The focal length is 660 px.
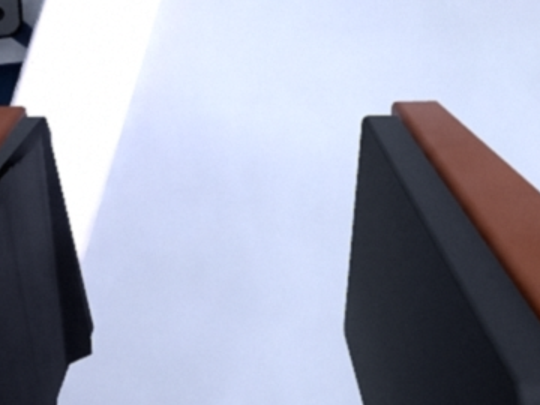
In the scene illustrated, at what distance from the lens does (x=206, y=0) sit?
0.651ft

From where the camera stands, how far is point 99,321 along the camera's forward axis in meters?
0.196

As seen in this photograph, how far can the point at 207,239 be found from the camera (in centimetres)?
19.7

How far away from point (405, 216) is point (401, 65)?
0.159m

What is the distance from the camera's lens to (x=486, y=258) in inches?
1.55

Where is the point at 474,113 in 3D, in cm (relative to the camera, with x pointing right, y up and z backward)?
(6.0, 2.7, -19.8)

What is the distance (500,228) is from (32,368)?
0.037 metres

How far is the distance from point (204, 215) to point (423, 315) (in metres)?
0.156

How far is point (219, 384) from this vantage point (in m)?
0.196

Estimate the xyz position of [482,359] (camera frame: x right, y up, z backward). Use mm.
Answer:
(11, -8, -34)

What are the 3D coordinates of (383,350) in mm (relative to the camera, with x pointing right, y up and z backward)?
(9, -12, -55)

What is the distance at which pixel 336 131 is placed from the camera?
198 millimetres

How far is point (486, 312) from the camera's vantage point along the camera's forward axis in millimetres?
35

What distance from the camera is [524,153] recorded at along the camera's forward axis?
7.77 inches

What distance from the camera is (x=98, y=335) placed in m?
0.196
